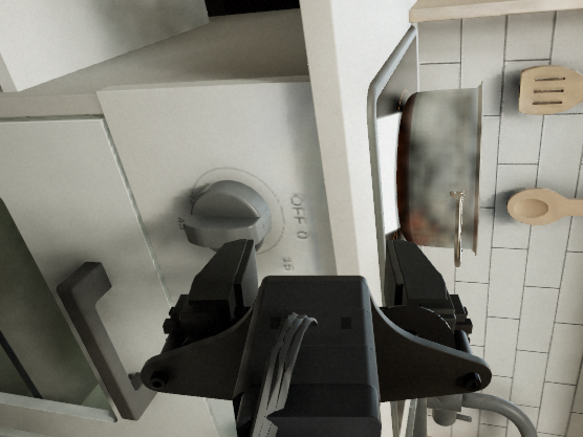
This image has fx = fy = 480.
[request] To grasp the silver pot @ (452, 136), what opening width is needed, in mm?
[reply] 52 millimeters
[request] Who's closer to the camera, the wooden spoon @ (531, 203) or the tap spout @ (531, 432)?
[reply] the wooden spoon
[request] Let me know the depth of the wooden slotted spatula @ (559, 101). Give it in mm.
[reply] 406 millimeters
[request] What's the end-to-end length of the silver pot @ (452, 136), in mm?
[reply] 105 millimeters
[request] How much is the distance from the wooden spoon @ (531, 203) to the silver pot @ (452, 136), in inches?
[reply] 8.3 inches
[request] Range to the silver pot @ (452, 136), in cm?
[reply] 29.3 centimeters
